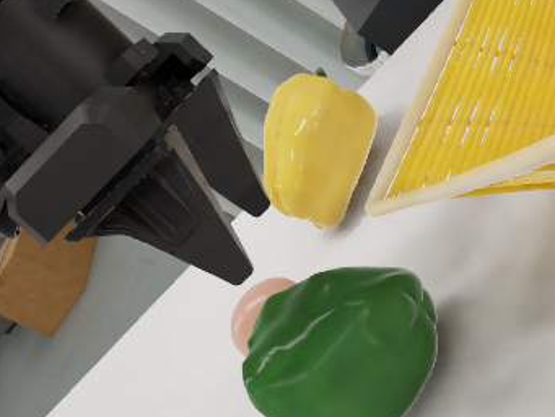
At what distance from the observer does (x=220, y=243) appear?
424 millimetres

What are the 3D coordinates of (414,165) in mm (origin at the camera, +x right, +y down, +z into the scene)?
(60, -19, 435)

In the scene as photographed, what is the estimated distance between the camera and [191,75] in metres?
0.545

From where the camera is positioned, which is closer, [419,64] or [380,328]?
[380,328]

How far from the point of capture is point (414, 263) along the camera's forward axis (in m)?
0.555

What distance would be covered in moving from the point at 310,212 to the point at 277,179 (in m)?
0.030

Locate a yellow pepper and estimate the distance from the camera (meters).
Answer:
(327, 121), 0.634 meters

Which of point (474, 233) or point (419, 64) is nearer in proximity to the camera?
point (474, 233)

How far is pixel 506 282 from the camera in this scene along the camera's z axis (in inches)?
18.38

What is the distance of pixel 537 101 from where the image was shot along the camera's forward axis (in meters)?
0.452

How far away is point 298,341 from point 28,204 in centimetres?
14.6

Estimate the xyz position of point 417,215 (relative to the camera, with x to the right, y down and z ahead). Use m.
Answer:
(0.081, 0.004, 0.578)

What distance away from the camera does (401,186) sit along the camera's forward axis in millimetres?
431

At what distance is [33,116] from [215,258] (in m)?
0.103

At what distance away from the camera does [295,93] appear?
651 millimetres

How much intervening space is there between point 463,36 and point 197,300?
1.477 ft

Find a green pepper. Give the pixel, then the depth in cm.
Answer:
(347, 375), 45.7 cm

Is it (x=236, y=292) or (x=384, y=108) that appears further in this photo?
(x=236, y=292)

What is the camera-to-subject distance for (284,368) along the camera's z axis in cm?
46.2
